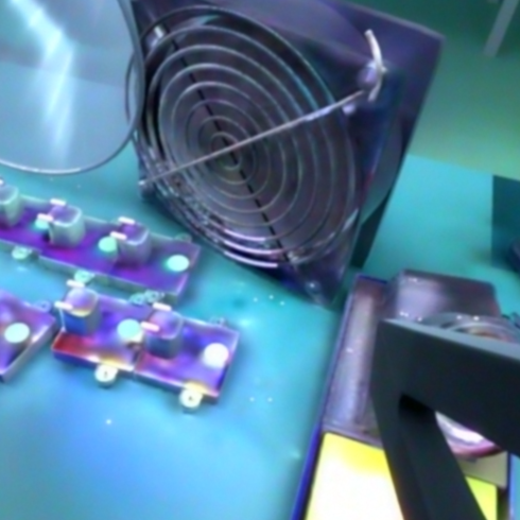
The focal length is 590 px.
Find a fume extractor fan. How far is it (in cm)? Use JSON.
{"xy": [322, 148], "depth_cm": 24.1}
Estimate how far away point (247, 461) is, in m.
0.23
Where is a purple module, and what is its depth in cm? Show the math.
Location: (171, 346)
Endpoints: (143, 351), (230, 368)
Size in pixels = sqrt((230 - 143)**2 + (368 - 351)**2) = 89 px
Real size ~ 3.7 cm
Distance = focal length * real size / size in pixels = 590 * 3.7 / 89 = 24.5 cm
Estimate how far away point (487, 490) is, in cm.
21.1
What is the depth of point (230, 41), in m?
0.24
